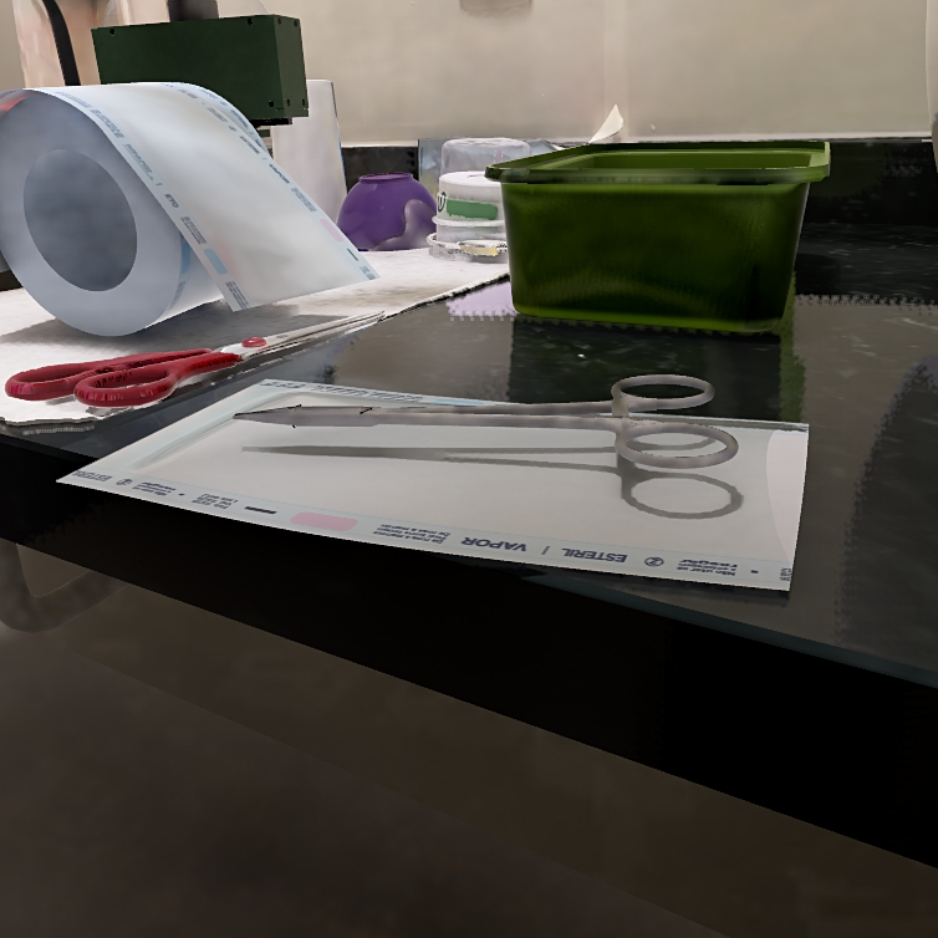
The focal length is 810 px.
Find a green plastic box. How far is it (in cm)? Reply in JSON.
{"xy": [615, 235], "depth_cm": 35.7}
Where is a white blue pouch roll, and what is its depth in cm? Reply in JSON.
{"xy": [137, 182], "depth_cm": 41.1}
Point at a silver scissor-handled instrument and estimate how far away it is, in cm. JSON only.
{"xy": [438, 417], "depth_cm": 23.1}
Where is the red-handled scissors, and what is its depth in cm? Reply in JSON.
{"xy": [132, 370], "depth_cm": 34.9}
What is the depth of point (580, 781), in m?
1.009
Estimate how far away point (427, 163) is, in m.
0.811
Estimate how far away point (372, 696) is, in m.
1.152
